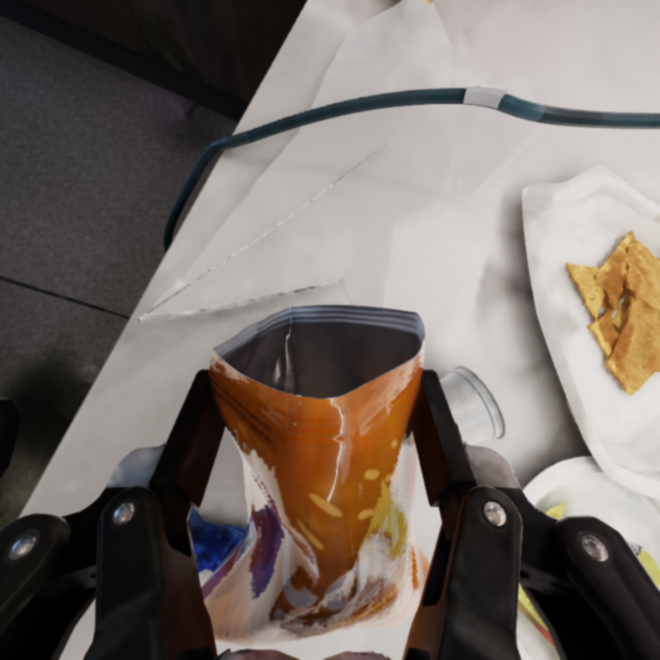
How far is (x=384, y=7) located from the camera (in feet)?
0.825

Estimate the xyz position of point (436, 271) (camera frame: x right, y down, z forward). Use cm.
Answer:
(8.2, -4.6, 21.9)

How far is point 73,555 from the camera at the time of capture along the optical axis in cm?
6.1

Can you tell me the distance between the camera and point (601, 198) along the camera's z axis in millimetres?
227

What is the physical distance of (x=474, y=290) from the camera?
0.220 metres

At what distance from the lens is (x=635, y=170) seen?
0.837ft

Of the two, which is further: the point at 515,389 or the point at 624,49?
the point at 624,49

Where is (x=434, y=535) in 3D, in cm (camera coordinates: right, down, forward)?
(7.0, 13.8, 18.9)

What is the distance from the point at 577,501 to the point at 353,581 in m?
0.230

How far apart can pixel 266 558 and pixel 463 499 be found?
66 mm

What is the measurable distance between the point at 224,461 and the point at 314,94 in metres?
0.287

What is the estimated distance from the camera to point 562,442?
209 millimetres

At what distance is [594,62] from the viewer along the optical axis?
0.269m

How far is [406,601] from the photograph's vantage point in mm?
101

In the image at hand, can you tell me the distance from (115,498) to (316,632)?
0.065m

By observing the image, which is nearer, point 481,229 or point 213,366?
point 213,366

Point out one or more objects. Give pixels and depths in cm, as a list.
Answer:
- corn chip [641,361]: 21.6 cm
- orange snack pack [291,400]: 5.3 cm

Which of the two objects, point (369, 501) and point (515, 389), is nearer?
point (369, 501)
